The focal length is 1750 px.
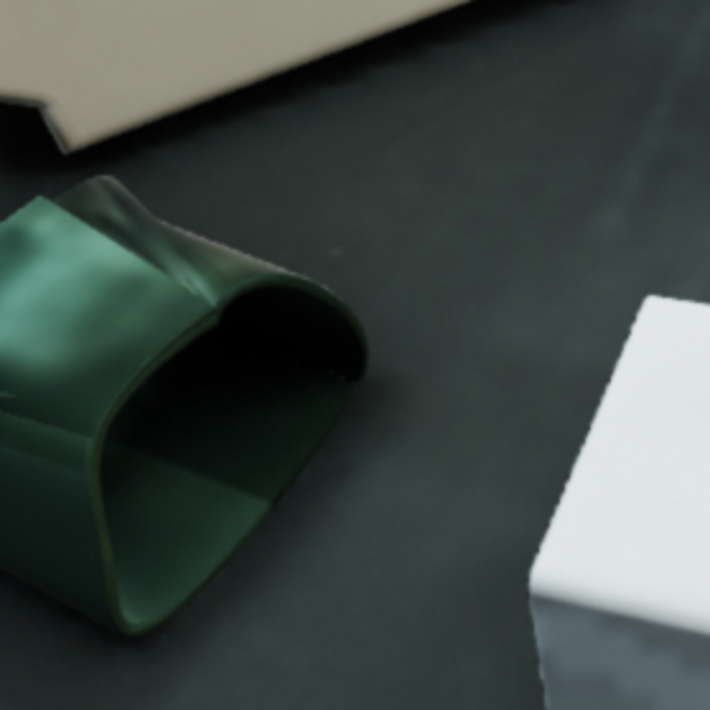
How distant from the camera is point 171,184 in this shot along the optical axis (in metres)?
0.253

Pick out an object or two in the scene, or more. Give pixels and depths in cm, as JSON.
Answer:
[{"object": "dark green curved band", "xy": [199, 375], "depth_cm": 22.2}]

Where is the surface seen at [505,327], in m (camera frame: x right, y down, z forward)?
(0.019, -0.004, 0.221)

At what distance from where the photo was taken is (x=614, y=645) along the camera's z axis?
14.7 centimetres

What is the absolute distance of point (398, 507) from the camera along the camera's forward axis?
0.665 ft

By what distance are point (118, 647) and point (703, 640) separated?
7.7 centimetres

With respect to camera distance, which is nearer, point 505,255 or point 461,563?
point 461,563

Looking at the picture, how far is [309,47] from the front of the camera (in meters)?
0.256

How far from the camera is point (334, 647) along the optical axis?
0.625 feet

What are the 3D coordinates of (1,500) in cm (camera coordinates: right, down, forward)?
(-3.8, 1.5, 19.1)

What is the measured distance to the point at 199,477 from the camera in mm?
209

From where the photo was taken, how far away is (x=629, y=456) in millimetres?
154

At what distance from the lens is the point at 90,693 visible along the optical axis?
19.2cm

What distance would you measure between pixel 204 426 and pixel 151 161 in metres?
0.057

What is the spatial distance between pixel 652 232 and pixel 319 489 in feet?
0.190

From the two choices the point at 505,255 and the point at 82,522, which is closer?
the point at 82,522
